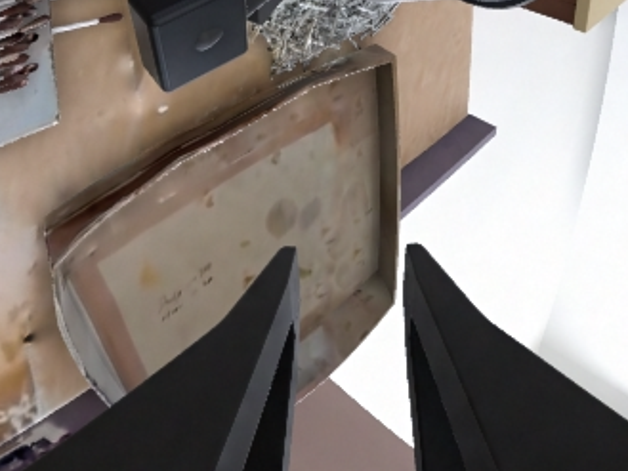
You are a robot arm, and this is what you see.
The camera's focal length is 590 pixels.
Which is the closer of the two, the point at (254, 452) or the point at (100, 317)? The point at (254, 452).
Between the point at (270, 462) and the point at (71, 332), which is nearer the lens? The point at (270, 462).
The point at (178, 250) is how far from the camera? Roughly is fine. About 0.51 m.
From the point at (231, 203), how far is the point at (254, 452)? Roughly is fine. About 0.44 m.
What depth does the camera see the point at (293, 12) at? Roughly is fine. About 0.47 m.
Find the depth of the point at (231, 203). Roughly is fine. About 0.53 m.
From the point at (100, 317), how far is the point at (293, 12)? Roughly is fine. About 0.31 m.
